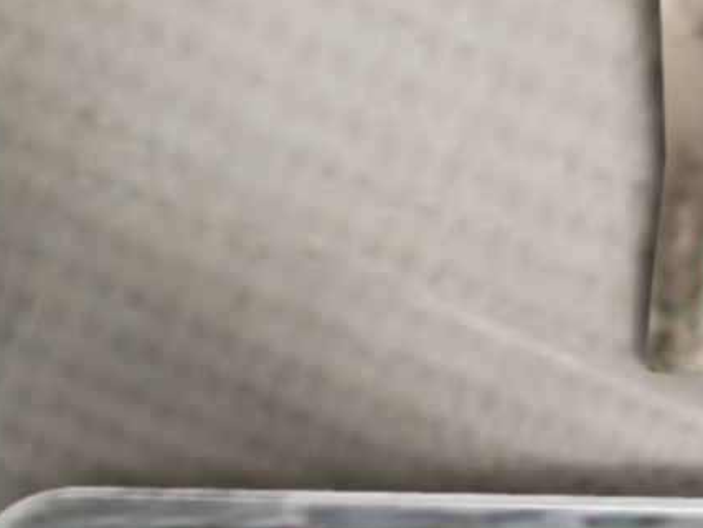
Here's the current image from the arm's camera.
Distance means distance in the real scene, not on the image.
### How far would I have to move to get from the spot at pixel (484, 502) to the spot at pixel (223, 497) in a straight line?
58 mm

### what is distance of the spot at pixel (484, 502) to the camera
The camera is 163 mm from the spot at pixel (484, 502).

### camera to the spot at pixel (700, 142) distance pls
Maybe 151 mm.

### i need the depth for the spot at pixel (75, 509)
Around 166 mm.

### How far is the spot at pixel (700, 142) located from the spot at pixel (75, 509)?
Around 153 mm, point to point.

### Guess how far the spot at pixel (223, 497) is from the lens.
That's 165 mm.

